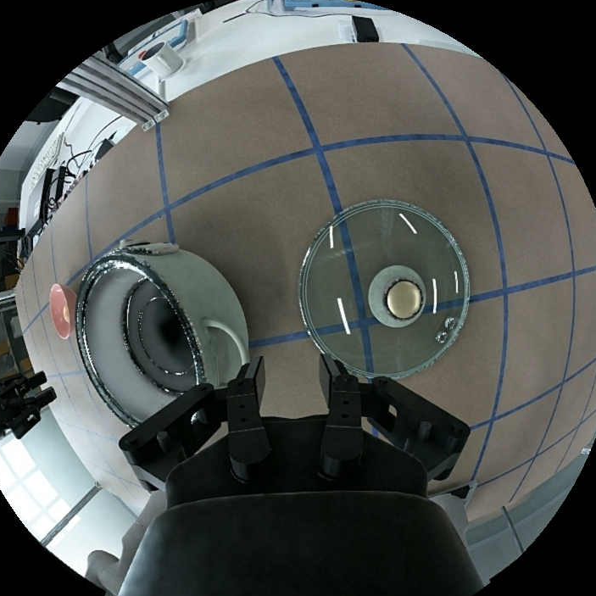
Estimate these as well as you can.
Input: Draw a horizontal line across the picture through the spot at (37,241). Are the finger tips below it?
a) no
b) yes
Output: b)
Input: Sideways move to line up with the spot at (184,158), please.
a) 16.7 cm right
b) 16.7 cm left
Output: b)
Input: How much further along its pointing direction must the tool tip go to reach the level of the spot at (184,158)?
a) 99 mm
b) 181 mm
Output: b)
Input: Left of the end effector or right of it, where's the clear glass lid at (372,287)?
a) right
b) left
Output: a)
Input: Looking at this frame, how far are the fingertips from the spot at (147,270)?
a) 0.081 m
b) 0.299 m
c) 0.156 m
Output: c)
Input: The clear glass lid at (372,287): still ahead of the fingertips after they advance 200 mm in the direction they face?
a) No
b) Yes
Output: a)
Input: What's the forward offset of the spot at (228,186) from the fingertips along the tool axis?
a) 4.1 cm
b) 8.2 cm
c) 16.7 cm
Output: c)
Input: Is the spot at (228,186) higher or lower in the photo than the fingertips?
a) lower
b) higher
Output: b)
